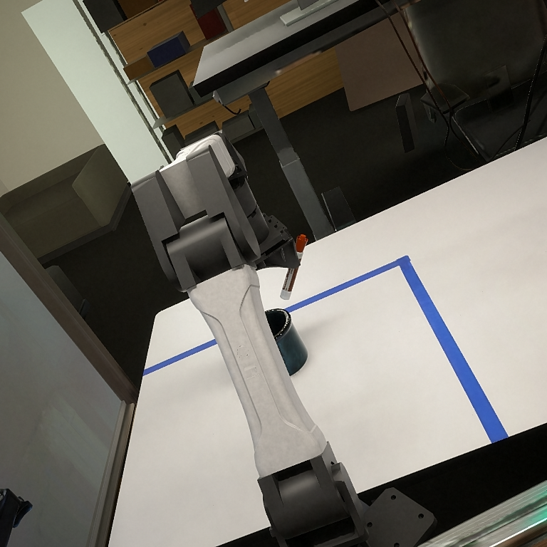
Q1. How far does point (465, 40) lie from the point of view of this shot (cm)?
A1. Roughly 210.7 centimetres.

Q2. If you measured from the camera, would point (332, 359) or point (486, 43) be closer?
A2. Point (332, 359).

Q3. Measured from the camera, is point (377, 424) farther than point (245, 329)? True or false?
A3. True.

Q4. Compute the depth of point (233, 217) in camera coordinates. Give it in cm.
A4. Roughly 56.3 centimetres.

Q5. camera to point (498, 239) distance pls
Give it in cm.
A5. Roughly 111.9 centimetres.

Q6. Please determine how far apart point (465, 40) and point (486, 43) are. Give it in cm.
A6. Roughly 7.7 centimetres.

